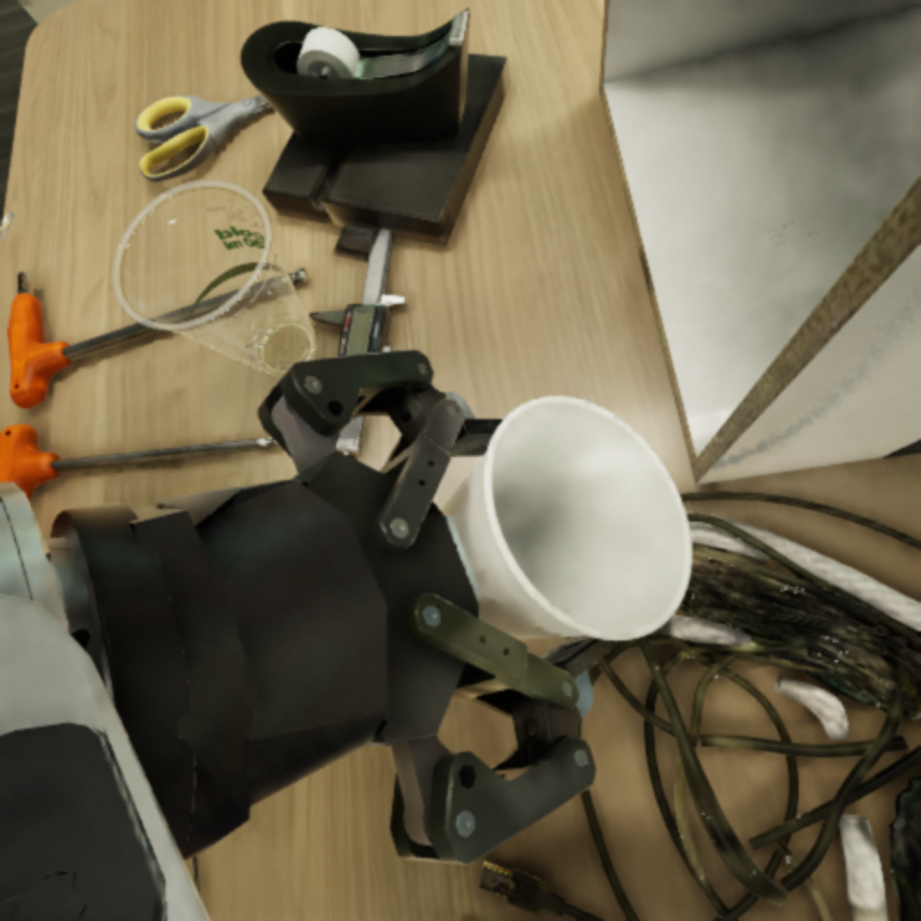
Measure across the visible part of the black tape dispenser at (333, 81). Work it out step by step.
True size ~ 14.4 cm
Edge pixels: (255, 87), (467, 73)
Apparent size = sqrt((467 - 255)**2 + (87 - 73)**2) = 212 px
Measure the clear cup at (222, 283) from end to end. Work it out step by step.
True size ~ 8.7 cm
Edge pixels: (199, 343), (257, 196)
Apparent size = sqrt((257 - 199)**2 + (343 - 196)**2) = 158 px
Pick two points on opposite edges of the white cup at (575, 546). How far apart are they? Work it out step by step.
True size ~ 8.4 cm
Edge pixels: (526, 403), (608, 640)
Apparent size = sqrt((608 - 526)**2 + (640 - 403)**2) = 251 px
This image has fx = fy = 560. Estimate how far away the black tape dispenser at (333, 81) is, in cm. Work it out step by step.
Depth = focal length * true size / apparent size = 560 * 14.4 / 212 = 38.0 cm
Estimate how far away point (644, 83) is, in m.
0.403
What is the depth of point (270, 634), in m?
0.107
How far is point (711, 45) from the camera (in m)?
0.391
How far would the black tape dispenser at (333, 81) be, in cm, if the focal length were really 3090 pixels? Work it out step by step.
Depth = focal length * true size / apparent size = 3090 * 14.4 / 212 = 209.9 cm
